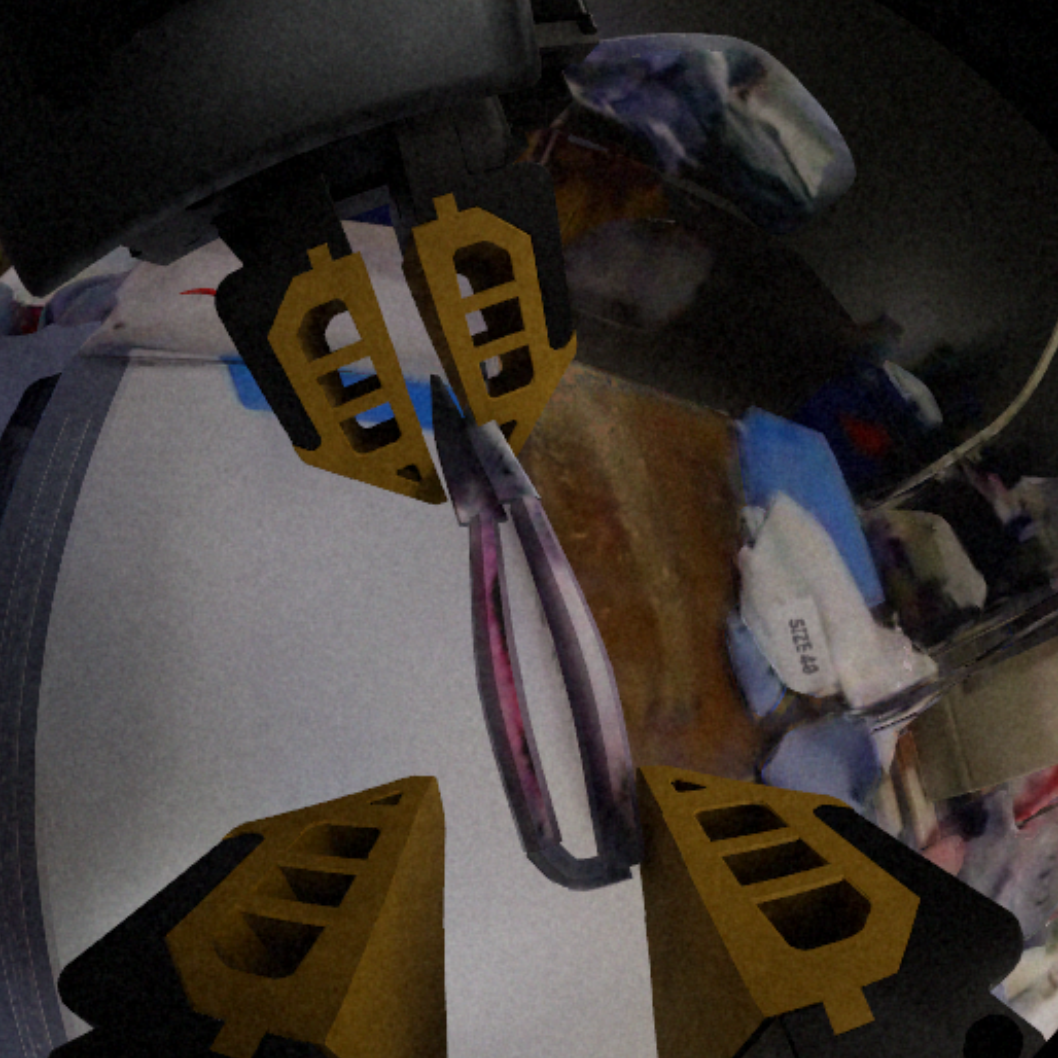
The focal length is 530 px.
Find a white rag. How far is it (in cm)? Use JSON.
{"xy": [801, 571], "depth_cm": 52.5}
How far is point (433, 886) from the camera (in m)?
0.069
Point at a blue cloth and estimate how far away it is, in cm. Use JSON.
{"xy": [820, 484], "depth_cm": 65.0}
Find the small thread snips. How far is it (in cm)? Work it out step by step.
Location: (478, 490)
Opposite edges: (473, 641), (592, 614)
Apparent size = sqrt((592 - 473)^2 + (641 - 614)^2) = 122 px
Actual size ≈ 2.2 cm
Depth = focal length * actual size / apparent size = 530 * 2.2 / 122 = 9.6 cm
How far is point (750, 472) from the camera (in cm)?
62.2
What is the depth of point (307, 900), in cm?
5.1
